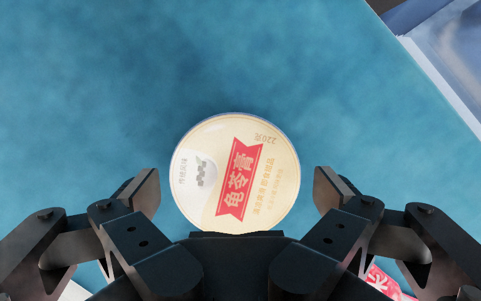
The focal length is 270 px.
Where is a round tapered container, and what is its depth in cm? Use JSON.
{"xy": [217, 169], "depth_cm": 15.4}
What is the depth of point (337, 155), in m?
0.20
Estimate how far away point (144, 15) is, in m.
0.18
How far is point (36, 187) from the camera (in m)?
0.21
